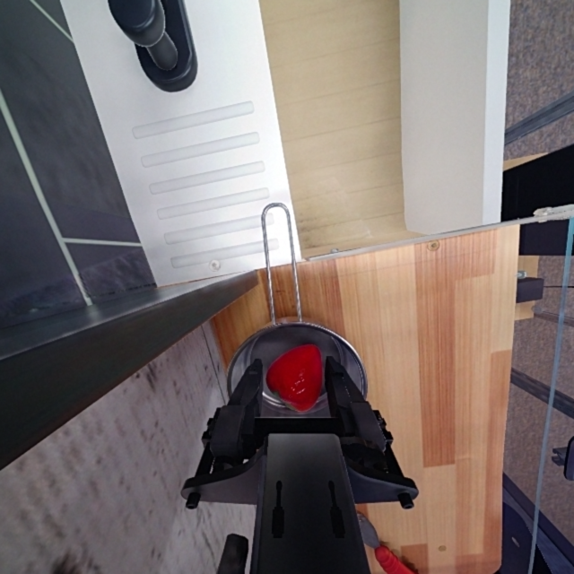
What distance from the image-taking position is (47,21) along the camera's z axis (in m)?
0.10

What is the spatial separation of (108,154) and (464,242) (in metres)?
0.26

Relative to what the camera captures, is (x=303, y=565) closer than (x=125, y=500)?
Yes

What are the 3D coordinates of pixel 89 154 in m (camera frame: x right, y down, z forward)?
(-0.123, -0.082, 0.108)

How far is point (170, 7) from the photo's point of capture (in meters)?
0.10

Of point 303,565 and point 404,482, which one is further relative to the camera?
point 404,482

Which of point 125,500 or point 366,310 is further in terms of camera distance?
point 366,310

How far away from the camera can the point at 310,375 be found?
0.12 metres

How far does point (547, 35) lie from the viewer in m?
0.52

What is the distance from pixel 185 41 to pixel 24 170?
0.369 ft

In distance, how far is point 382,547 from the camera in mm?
183

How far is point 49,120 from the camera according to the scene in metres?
0.09

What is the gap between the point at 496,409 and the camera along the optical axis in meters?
0.16

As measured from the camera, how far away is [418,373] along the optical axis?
0.15 meters

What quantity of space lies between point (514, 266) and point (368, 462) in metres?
0.18

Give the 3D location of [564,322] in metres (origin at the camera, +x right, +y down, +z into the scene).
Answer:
(0.730, 0.093, 0.457)

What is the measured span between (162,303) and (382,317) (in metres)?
0.15
